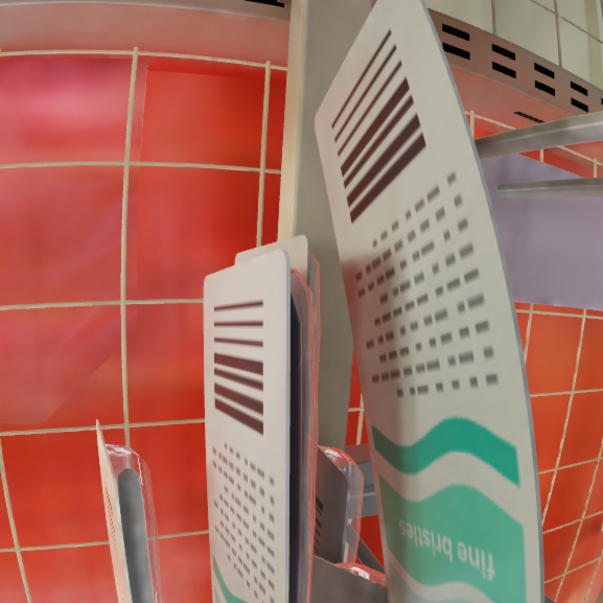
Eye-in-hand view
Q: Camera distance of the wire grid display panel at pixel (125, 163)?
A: 21.9 cm
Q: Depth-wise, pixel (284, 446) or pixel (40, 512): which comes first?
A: pixel (284, 446)
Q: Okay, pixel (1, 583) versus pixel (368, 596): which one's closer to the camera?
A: pixel (368, 596)
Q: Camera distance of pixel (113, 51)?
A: 21.2 cm
